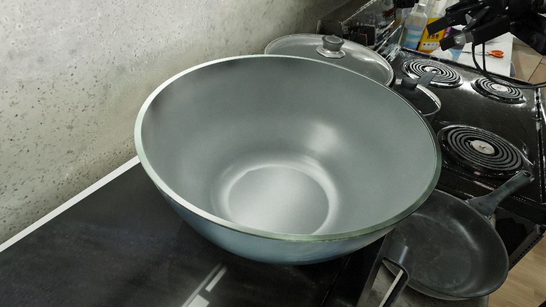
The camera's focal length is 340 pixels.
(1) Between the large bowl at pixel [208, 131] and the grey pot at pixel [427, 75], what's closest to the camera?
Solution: The large bowl.
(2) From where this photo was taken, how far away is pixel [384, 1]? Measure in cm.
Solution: About 103.8 centimeters.
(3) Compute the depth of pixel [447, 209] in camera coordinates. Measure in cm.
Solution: About 77.6 centimeters.
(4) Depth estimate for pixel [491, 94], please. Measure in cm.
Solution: About 118.3 centimeters.
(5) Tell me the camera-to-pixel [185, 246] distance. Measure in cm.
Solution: About 36.1 centimeters.
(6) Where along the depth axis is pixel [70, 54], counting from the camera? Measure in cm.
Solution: About 37.2 centimeters.
